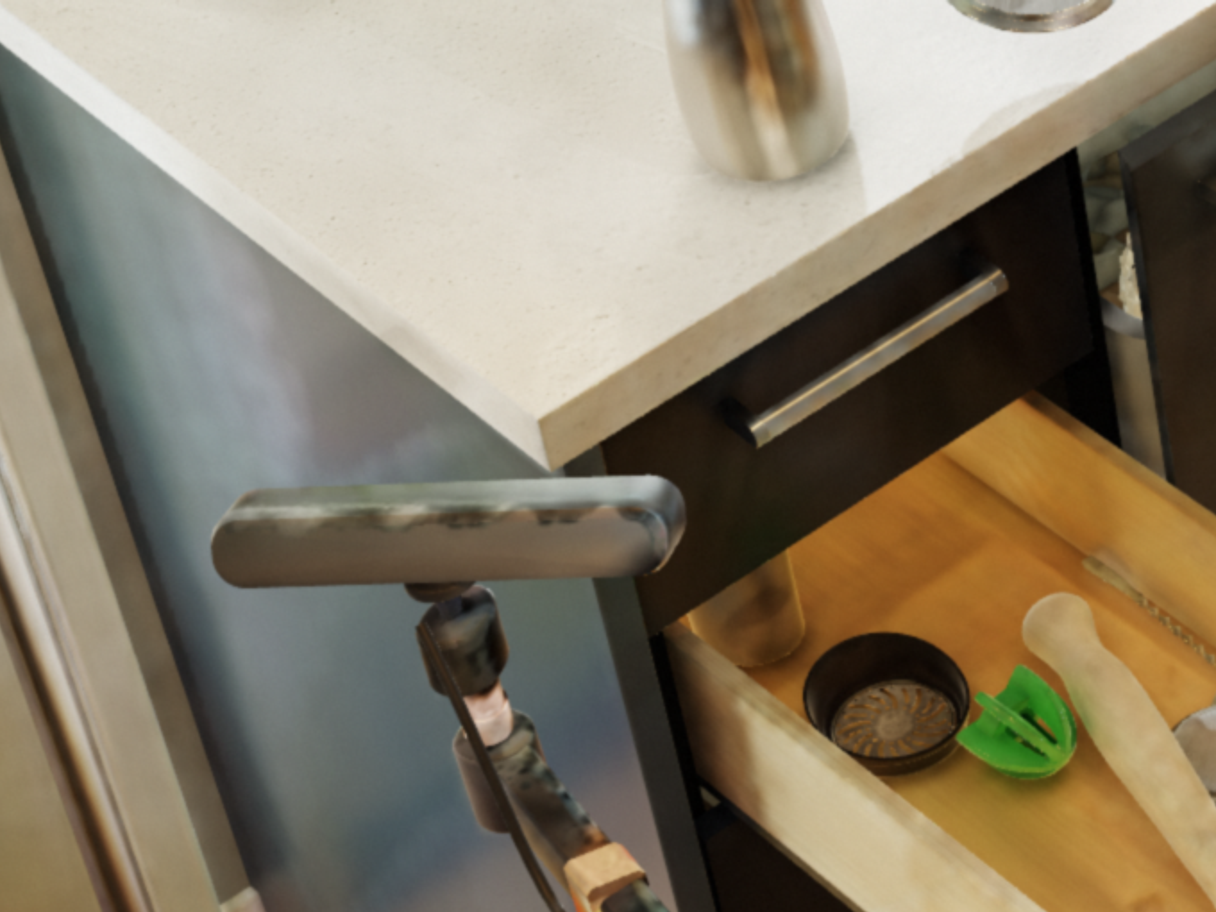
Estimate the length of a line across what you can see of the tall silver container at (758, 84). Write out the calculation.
Physical size ≈ 8.8 cm
Endpoints: (676, 96), (843, 72)
Size in the image = √((843 - 676)² + (96 - 72)²) = 169 px
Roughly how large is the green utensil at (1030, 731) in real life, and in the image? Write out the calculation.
Physical size ≈ 6.1 cm
Endpoints: (976, 695), (1070, 758)
Size in the image = √((1070 - 976)² + (758 - 695)²) = 113 px
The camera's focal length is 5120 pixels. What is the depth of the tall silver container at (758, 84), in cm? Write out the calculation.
Distance = focal length × physical size / size in the image = 5120 × 8.8 / 169 = 266.6 cm
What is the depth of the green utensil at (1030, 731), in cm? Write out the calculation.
Distance = focal length × physical size / size in the image = 5120 × 6.1 / 113 = 276.4 cm
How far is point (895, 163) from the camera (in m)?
2.671
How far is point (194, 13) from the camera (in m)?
2.858
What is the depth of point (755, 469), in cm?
270.7
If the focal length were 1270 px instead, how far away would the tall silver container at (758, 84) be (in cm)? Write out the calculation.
Distance = focal length × physical size / size in the image = 1270 × 8.8 / 169 = 66.1 cm
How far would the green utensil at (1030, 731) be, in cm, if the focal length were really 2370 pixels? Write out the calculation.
Distance = focal length × physical size / size in the image = 2370 × 6.1 / 113 = 127.9 cm
